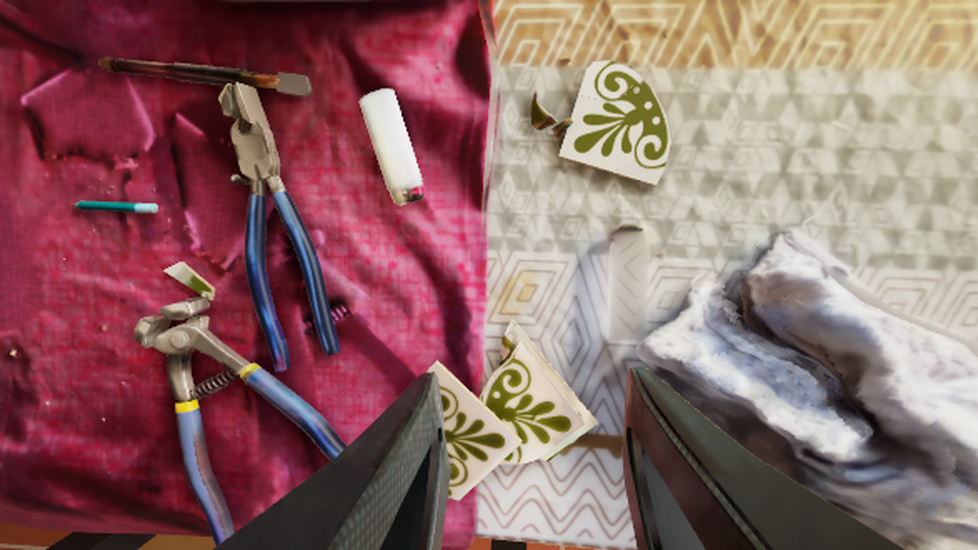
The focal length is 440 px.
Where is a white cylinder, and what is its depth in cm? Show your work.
Pixel: (397, 149)
Opposite edges: (374, 91), (411, 203)
Apparent size = √((411 - 374)² + (203 - 91)²) = 118 px
Actual size ≈ 7.8 cm
Distance from the camera = focal length × actual size / apparent size = 440 × 7.8 / 118 = 29.1 cm
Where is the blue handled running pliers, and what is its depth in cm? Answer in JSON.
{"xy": [260, 142], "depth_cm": 30.1}
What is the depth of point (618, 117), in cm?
29.4
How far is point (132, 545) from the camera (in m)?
0.518
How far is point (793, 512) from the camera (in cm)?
4.9
